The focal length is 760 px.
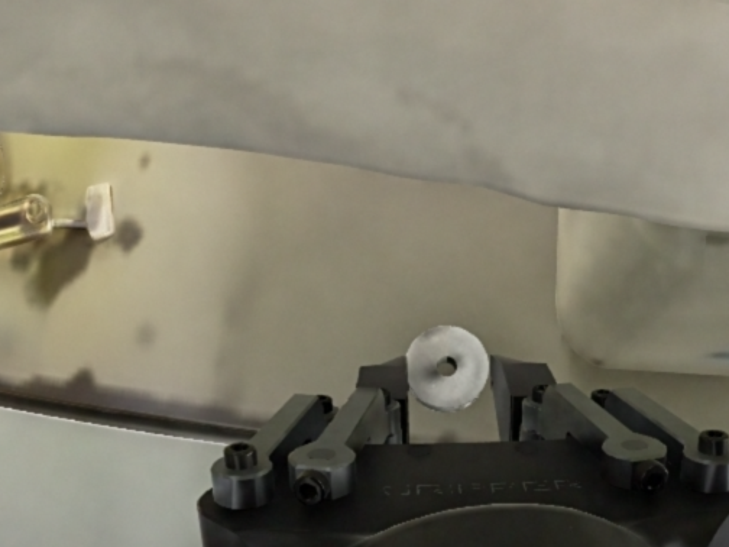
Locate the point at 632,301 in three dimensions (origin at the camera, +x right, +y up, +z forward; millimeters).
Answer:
(72, -8, 196)

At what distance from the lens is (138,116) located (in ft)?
0.416

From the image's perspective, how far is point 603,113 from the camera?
102mm

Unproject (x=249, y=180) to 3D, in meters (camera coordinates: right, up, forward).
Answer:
(-0.045, 0.036, 0.292)

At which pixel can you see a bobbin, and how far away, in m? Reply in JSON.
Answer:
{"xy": [446, 343], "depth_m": 0.230}

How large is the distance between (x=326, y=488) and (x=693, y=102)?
0.259 ft

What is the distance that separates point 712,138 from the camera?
4.03 inches

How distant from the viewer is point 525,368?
0.192 metres

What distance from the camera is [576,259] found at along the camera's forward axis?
22.8 centimetres

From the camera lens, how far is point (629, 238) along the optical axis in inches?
7.04

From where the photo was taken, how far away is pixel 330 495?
0.117 metres

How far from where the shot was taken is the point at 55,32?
0.103m

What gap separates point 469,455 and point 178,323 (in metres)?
0.168

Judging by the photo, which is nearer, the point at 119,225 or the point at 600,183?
the point at 600,183

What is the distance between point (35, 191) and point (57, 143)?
0.023m

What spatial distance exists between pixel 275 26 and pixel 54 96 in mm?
51
